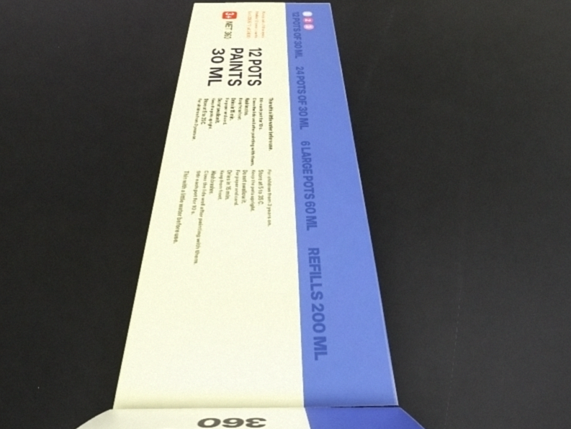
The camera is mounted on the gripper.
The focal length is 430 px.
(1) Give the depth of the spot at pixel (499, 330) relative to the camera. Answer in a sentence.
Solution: The camera is 0.164 m from the spot at pixel (499, 330).
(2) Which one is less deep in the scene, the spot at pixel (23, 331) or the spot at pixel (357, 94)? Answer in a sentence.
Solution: It looks like the spot at pixel (23, 331) is nearer.
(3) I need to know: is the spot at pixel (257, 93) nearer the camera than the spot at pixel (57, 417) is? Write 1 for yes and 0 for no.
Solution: 0
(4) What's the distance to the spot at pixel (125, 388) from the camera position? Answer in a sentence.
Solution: The camera is 0.106 m from the spot at pixel (125, 388).
